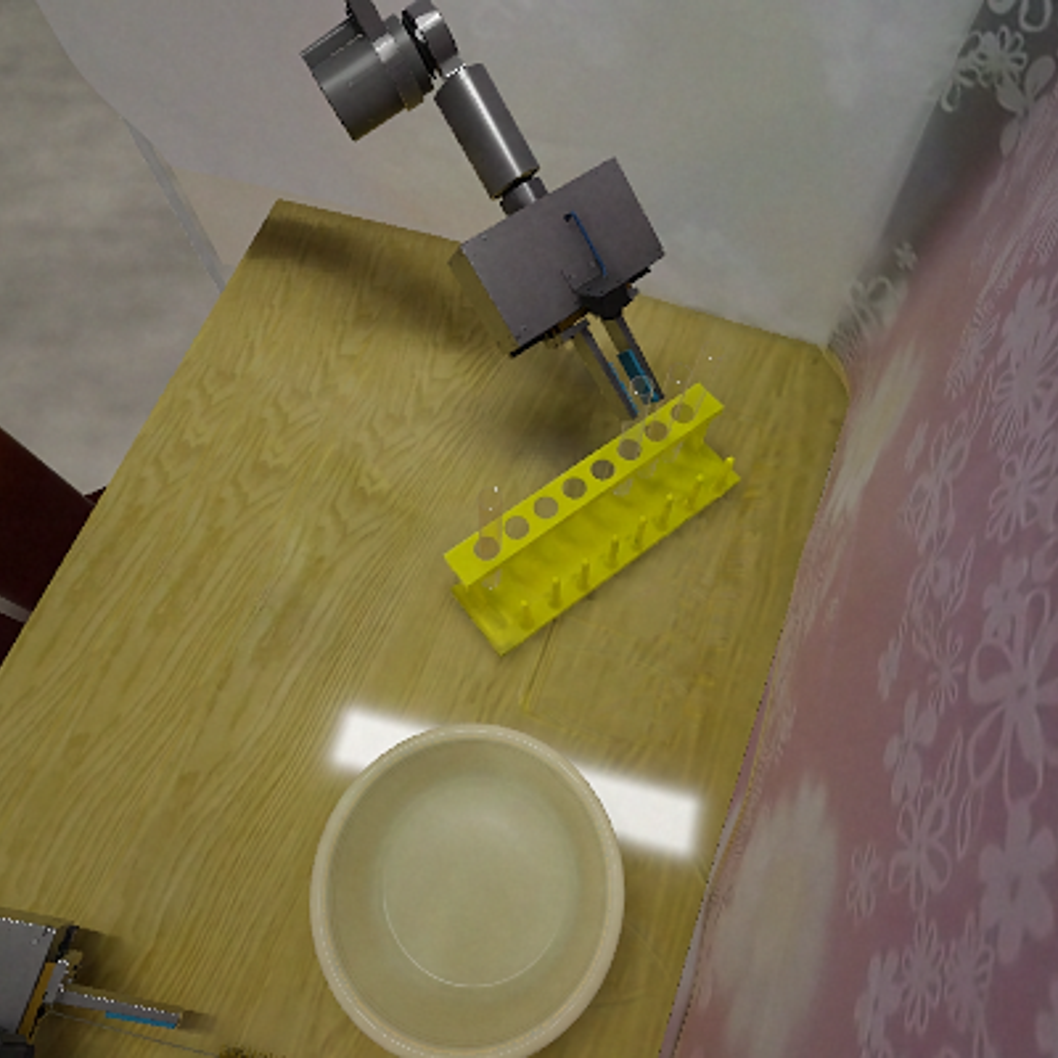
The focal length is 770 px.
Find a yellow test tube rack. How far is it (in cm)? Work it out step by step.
Pixel: (548, 580)
Endpoints: (466, 611), (706, 435)
Apparent span = √((706 − 466)² + (611 − 435)²) = 298 px
Actual span ≈ 28.8 cm
Distance = focal length × actual span ÷ apparent span = 770 × 28.8 ÷ 298 = 74.4 cm
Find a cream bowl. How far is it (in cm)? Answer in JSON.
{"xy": [490, 897], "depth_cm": 62.0}
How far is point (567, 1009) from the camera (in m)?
0.521
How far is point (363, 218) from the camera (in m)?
0.932
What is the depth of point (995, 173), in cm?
54.2
